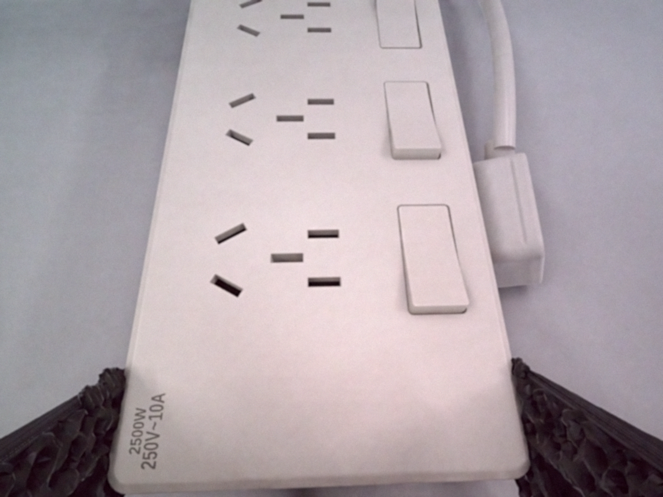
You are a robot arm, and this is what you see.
Determine whether the spot at pixel x=33, y=290 is positioned farther from the camera than the white power strip near x=292, y=186. Answer: yes
The white power cord near x=506, y=106 closer than 30 cm to the lens? Answer: yes
Identify the one closer to the camera: the spot at pixel x=57, y=140 or the spot at pixel x=333, y=42. Answer: the spot at pixel x=333, y=42
What's the distance to the spot at pixel x=652, y=347 from the camera position? Answer: 13.6 cm
Where along the depth axis is the spot at pixel x=531, y=337, counting from the camera? Answer: 13.7 cm
Who's farther from the camera here, the spot at pixel x=614, y=143 or the spot at pixel x=463, y=310? Answer: the spot at pixel x=614, y=143
